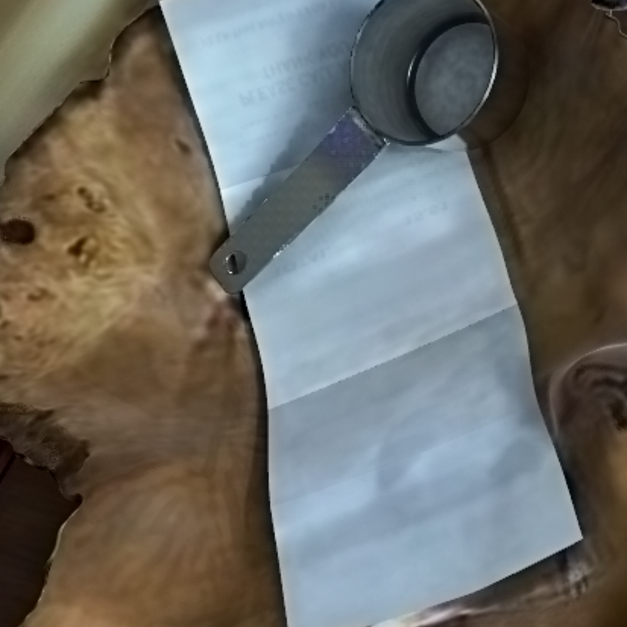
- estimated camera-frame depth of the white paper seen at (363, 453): 0.467 metres.
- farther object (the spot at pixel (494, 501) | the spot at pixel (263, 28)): The spot at pixel (263, 28).
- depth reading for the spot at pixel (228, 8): 0.555 metres.
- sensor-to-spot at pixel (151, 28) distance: 0.573 metres.
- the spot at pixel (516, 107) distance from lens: 0.520 metres.
